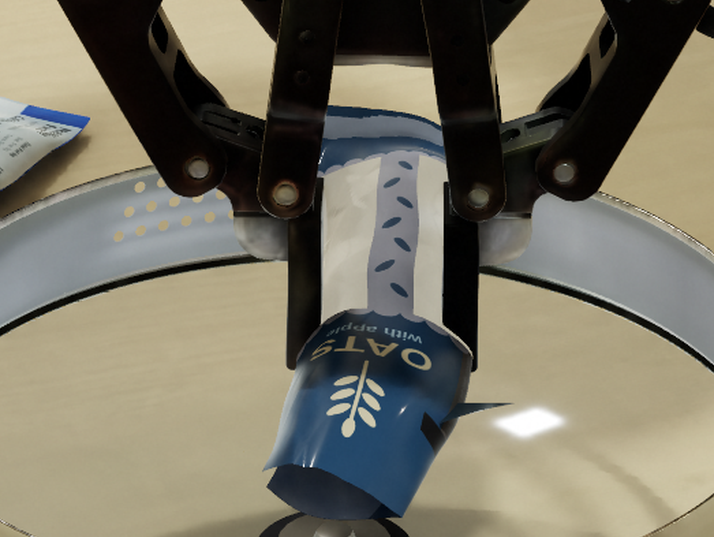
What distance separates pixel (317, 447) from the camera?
67 centimeters

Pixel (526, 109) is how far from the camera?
104 centimeters

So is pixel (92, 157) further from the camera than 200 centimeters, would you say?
No

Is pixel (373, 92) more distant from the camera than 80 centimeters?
Yes

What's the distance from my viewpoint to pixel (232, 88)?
105 centimeters

